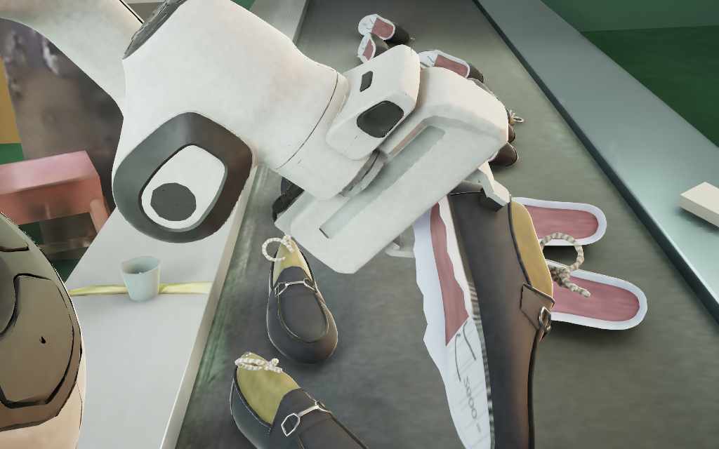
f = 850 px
**How far should the jaws open to grab the dark shoe at (307, 338) in mm?**
~73mm

**Tell me the distance from the viewpoint to the dark shoe at (307, 338). [mm]**
~1027mm

